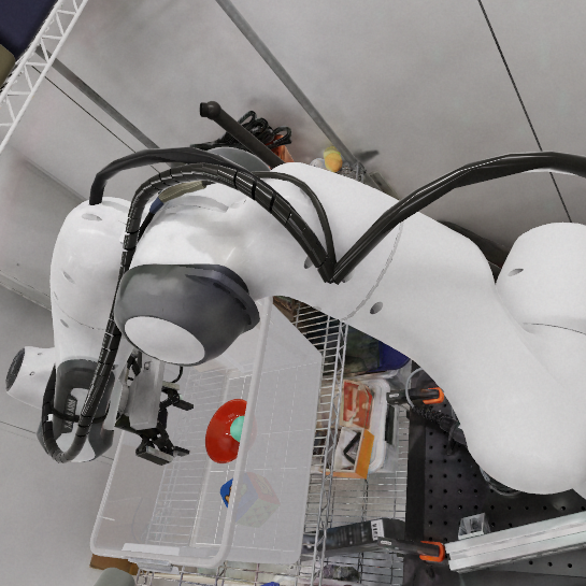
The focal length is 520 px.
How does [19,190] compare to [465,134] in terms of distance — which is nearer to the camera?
[465,134]

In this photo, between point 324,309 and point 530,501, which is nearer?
point 324,309

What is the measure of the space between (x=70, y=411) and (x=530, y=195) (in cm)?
151.1

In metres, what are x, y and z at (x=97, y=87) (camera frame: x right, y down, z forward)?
(-0.582, -0.606, 1.563)

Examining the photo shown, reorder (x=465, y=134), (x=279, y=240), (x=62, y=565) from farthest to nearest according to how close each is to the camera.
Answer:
(x=62, y=565)
(x=465, y=134)
(x=279, y=240)

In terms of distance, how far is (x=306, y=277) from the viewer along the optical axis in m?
0.390

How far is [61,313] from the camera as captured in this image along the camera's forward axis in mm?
530

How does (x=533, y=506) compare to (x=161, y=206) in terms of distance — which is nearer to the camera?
(x=161, y=206)

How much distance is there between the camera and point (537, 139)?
1.459 metres

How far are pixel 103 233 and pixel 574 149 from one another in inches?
56.26

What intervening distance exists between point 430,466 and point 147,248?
68.2 cm

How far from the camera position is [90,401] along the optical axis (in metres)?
0.460

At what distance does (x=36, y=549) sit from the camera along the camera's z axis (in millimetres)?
1663

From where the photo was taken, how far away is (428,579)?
2.645 feet

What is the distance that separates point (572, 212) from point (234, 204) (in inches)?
61.66

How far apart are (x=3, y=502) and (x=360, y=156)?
1580 mm

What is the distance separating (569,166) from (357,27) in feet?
3.648

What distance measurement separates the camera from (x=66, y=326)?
1.775 ft

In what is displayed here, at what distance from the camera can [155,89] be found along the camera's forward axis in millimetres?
1534

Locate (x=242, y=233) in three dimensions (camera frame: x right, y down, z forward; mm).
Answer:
(-39, -45, 401)

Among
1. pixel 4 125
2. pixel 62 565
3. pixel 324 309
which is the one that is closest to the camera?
pixel 324 309

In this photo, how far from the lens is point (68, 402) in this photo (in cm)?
59.2

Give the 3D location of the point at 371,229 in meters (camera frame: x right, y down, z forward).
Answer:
(0.051, -0.041, 0.342)
